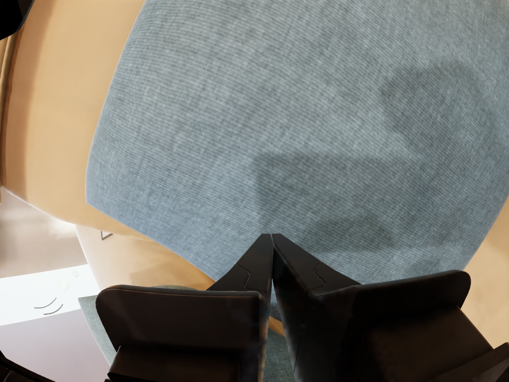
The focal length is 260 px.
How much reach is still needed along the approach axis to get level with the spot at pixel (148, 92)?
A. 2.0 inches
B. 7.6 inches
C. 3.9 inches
A
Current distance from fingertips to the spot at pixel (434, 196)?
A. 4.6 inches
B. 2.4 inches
A
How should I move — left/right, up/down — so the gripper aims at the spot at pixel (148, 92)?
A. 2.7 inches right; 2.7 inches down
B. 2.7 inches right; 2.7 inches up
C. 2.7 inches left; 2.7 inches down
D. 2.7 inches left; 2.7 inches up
D
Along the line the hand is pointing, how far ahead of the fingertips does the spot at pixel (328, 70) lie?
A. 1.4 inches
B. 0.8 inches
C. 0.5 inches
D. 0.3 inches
A
